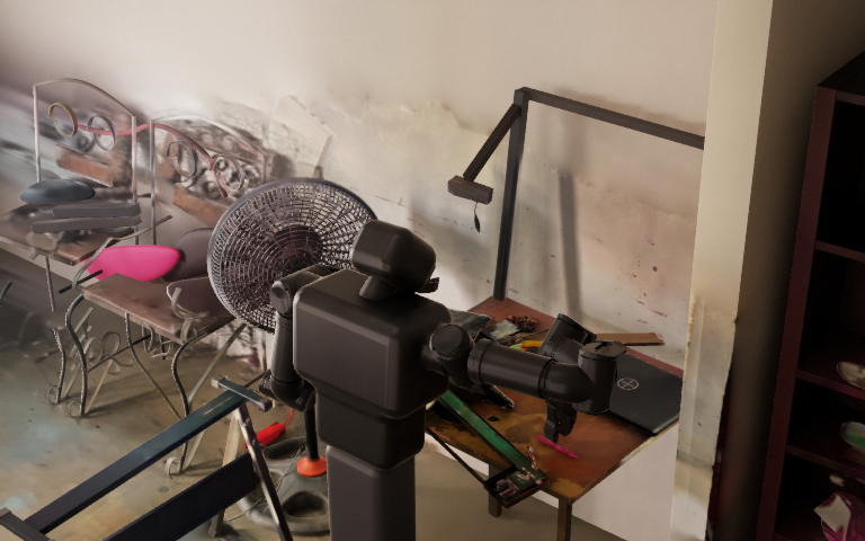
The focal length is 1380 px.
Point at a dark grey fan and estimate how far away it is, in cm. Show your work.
Pixel: (296, 254)
Opposite edges: (218, 297), (349, 189)
Size in the image = sqrt((349 - 218)^2 + (297 - 189)^2) = 170 px
True size ≈ 47.6 cm
Depth = focal length * true size / size in the image = 1380 * 47.6 / 170 = 386.4 cm
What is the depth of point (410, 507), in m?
3.197
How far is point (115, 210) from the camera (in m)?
4.542
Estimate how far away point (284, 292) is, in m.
3.091
